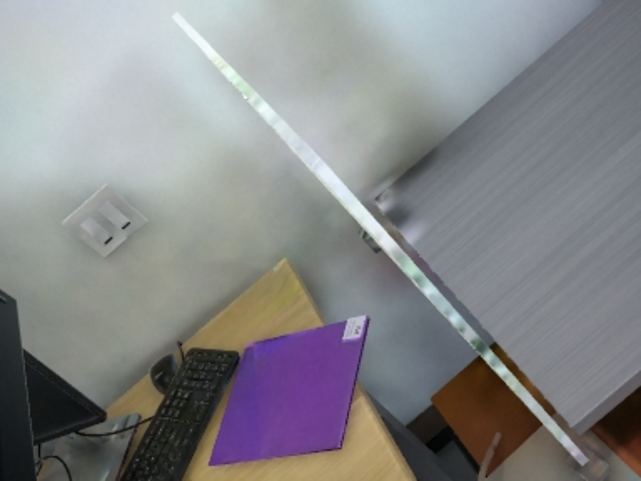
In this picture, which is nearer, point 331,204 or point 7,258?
point 7,258

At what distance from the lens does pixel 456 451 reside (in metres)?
1.986

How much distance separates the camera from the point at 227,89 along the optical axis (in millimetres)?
1508

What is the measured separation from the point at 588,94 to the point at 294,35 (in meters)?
0.562

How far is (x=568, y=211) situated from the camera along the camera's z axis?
1.302 metres

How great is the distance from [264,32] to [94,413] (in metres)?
0.738

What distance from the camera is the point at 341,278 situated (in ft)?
5.880

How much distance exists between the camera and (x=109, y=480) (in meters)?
1.506

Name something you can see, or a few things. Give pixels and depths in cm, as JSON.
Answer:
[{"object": "black keyboard", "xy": [181, 416], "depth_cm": 147.4}, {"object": "black computer mouse", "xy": [164, 371], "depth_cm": 157.7}, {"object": "purple folder", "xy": [309, 405], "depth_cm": 130.6}]

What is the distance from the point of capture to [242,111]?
1.537 meters

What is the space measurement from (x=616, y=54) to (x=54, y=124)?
3.454ft

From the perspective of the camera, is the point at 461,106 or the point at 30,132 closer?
the point at 30,132

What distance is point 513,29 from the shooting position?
1.625 m

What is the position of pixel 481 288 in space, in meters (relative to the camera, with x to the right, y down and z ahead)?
(0.269, 0.079, 1.311)

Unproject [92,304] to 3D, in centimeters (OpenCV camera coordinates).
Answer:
(-46.4, 13.1, 163.8)

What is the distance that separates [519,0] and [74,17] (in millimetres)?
864

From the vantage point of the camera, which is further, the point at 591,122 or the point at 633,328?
the point at 591,122

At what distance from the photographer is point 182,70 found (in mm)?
1467
